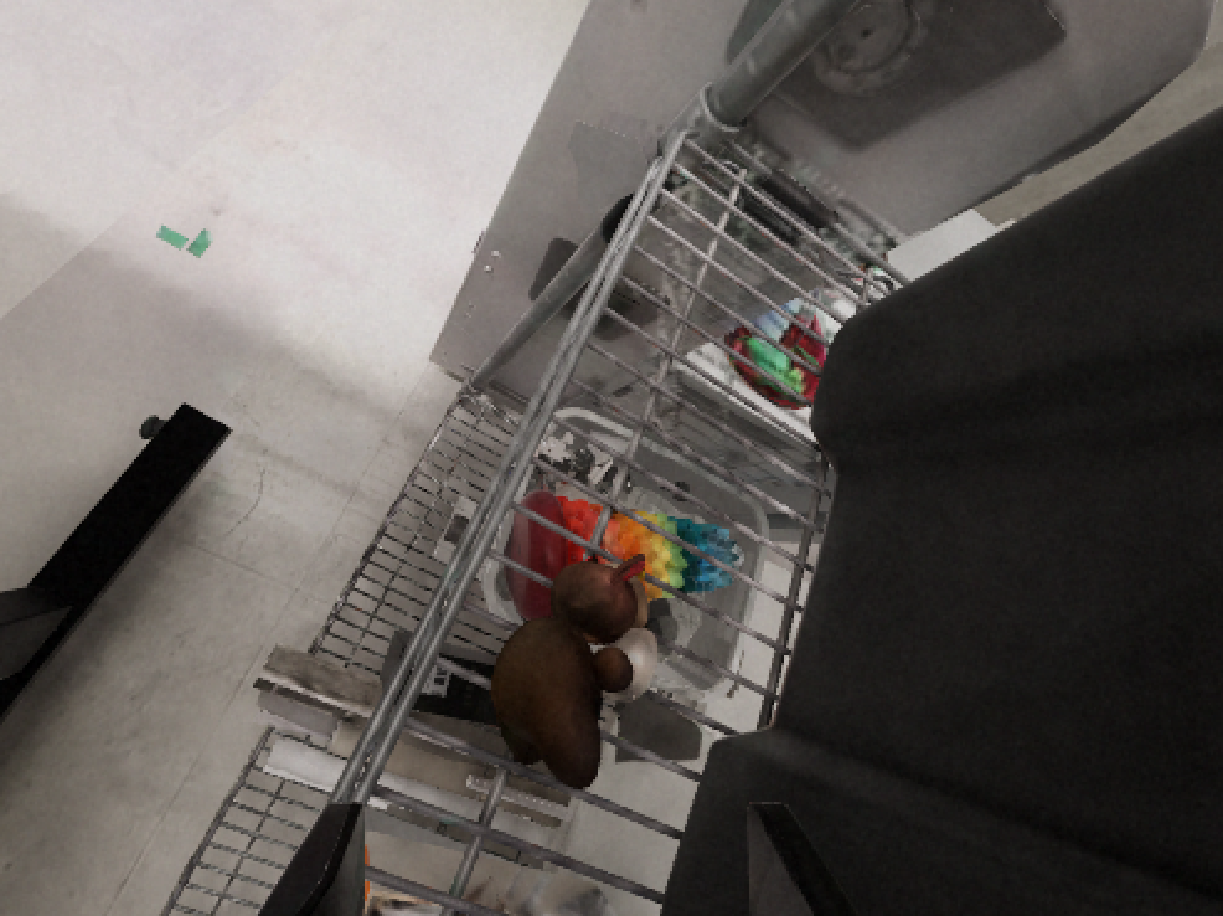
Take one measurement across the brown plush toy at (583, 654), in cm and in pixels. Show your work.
Real size ≈ 8.0 cm
Endpoints: (520, 762), (642, 554)
Size in pixels = √((642 - 520)² + (762 - 554)²) = 241 px
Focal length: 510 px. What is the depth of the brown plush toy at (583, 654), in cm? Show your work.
Distance from the camera = focal length · real size / size in pixels = 510 · 8.0 / 241 = 16.9 cm
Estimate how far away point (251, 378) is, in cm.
83.8
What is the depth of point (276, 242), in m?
0.903
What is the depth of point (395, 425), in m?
0.903
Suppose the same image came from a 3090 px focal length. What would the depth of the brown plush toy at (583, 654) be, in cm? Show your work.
Distance from the camera = focal length · real size / size in pixels = 3090 · 8.0 / 241 = 102.6 cm
